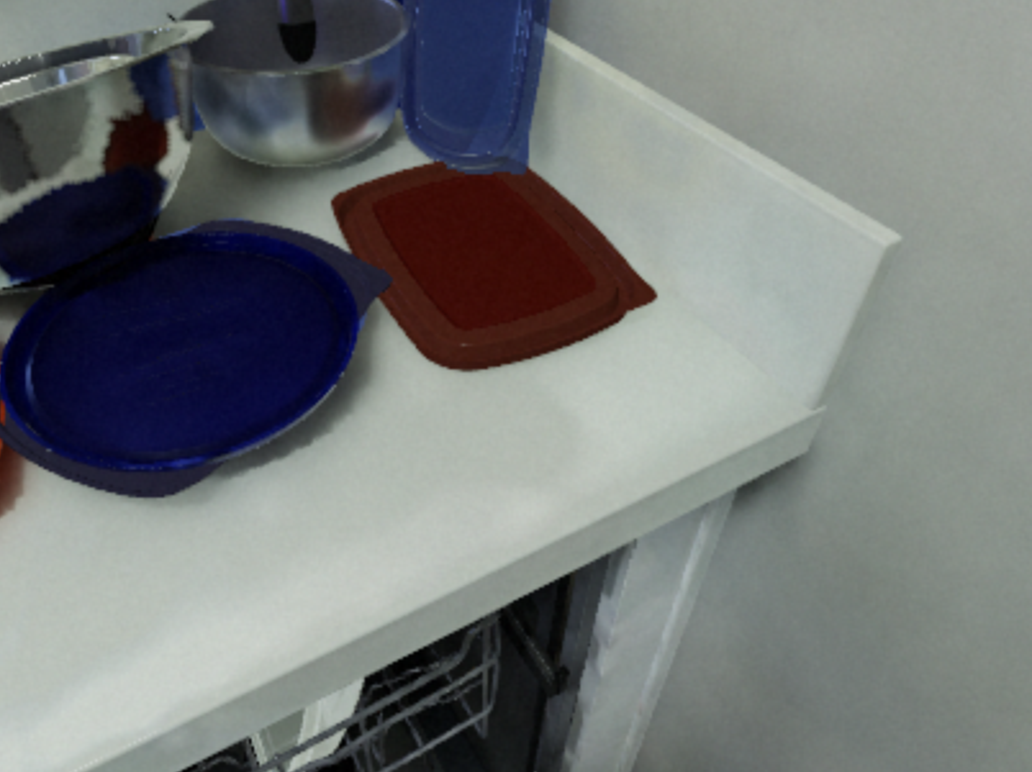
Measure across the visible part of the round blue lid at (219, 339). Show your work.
Actual size ≈ 19.0 cm
Edge pixels: (6, 410), (352, 295)
Apparent size = √((352 − 6)² + (410 − 295)²) = 365 px
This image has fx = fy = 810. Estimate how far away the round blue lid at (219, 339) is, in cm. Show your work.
Depth = focal length × actual size ÷ apparent size = 810 × 19.0 ÷ 365 = 42.2 cm
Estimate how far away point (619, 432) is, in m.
0.428
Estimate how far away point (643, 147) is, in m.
0.488
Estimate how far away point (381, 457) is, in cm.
41.8
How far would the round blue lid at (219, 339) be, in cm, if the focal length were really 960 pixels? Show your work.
Depth = focal length × actual size ÷ apparent size = 960 × 19.0 ÷ 365 = 50.0 cm
